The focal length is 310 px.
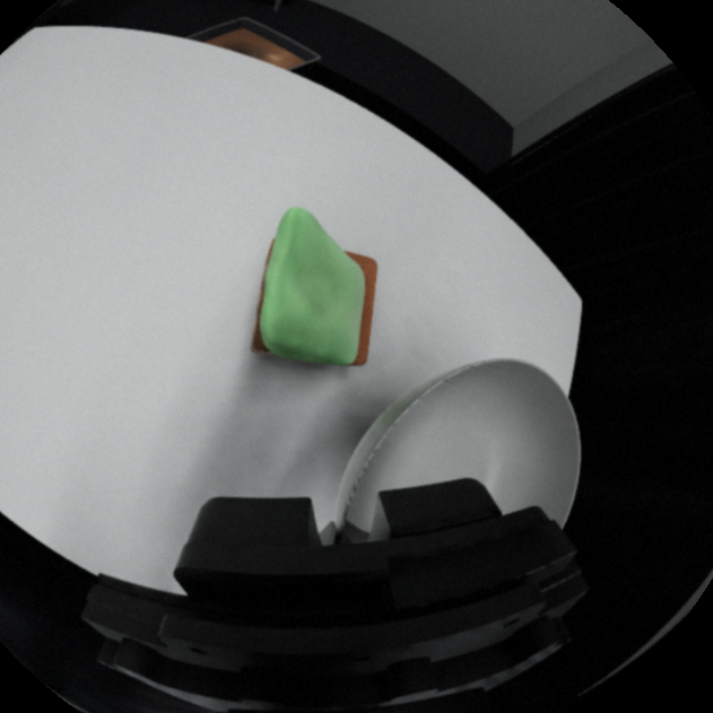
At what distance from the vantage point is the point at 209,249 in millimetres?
227

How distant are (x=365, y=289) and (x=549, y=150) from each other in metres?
1.454

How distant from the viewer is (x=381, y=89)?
4.030ft

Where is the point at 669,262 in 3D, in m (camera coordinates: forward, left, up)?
(0.419, -0.734, 0.205)

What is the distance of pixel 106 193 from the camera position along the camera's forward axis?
18.5 cm

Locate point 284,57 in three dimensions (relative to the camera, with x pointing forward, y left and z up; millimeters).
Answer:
(806, 269, 1244)

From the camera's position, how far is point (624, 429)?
0.453 m

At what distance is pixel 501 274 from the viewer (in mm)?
363

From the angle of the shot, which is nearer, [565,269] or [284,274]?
[284,274]

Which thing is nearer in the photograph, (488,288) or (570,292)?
(488,288)

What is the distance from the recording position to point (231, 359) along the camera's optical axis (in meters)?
0.232

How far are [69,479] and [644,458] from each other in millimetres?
838

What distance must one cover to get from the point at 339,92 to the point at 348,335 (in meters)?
1.601

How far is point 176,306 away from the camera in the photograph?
21.5 cm

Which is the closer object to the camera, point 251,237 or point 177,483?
point 177,483

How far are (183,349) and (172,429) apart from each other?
66 mm

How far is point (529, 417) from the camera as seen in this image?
7.53 inches

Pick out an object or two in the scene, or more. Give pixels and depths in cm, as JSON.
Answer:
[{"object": "green block", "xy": [316, 297], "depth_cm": 16.4}]
